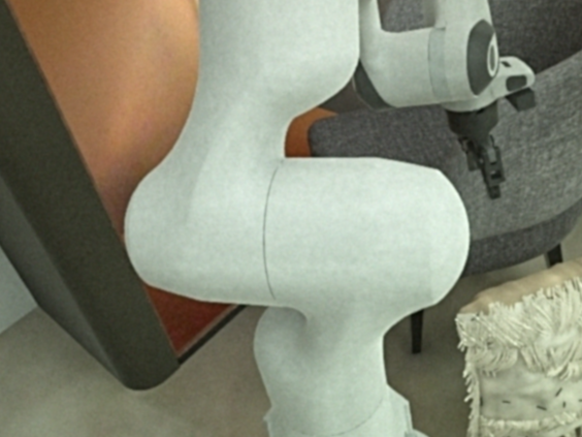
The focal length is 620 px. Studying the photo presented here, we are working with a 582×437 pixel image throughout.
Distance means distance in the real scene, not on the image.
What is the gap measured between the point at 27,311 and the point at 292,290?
1851 millimetres

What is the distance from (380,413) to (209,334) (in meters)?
1.296

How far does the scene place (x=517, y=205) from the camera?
1250mm

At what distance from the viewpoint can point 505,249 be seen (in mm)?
1364

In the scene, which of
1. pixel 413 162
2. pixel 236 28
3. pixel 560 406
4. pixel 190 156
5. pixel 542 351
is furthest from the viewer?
pixel 413 162

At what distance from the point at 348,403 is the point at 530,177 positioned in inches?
32.53

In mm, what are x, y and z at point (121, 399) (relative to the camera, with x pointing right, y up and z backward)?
(-464, -494, -1720)

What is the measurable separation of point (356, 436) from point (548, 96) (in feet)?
2.556

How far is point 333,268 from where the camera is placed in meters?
0.403

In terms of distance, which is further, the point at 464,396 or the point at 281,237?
the point at 464,396

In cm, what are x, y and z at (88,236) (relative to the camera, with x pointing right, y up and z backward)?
(-45.0, -3.9, -138.3)

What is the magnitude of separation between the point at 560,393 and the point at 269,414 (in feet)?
2.838

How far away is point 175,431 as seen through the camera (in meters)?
1.614

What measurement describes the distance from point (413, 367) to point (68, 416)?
0.937 metres

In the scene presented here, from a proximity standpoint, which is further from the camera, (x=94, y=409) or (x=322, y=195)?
(x=94, y=409)

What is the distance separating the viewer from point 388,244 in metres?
0.392

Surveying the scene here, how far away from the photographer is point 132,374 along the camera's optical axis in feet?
5.512

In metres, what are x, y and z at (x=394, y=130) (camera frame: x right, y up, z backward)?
(0.276, 0.234, -1.652)

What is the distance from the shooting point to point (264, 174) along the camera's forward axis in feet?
1.413

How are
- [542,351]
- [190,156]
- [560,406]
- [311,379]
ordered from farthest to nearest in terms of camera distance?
[560,406], [542,351], [311,379], [190,156]

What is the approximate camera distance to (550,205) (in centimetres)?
127.8

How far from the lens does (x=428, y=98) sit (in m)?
0.791

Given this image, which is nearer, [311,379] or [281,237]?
[281,237]
